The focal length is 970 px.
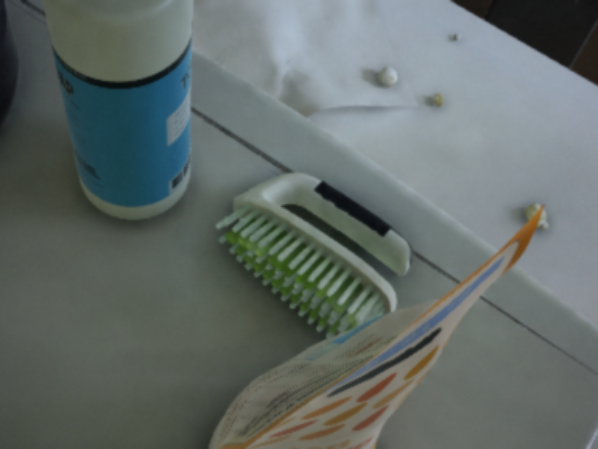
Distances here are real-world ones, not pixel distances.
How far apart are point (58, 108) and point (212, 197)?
4.15 inches

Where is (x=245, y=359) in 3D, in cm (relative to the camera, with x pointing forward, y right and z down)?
(50.2, -2.8, 7.0)

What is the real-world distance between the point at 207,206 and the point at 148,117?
0.11 metres

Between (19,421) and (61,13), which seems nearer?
(61,13)

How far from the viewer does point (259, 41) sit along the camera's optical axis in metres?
0.95

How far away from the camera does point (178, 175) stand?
0.51 m

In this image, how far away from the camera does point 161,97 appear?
1.416 ft

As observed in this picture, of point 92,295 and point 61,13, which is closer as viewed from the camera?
point 61,13

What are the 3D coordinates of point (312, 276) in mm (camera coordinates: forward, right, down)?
(483, 7, 26)

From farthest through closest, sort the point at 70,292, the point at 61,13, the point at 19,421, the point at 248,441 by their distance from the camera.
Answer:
the point at 70,292, the point at 19,421, the point at 61,13, the point at 248,441

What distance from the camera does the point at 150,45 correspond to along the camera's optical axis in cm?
39.5

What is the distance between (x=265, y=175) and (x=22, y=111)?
14.5 centimetres

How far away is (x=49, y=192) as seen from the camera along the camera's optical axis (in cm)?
53.4

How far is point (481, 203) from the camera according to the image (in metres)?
0.92

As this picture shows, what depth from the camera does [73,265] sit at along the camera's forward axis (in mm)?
516

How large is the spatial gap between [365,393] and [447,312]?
0.142 ft

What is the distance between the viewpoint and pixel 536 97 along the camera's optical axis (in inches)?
38.38
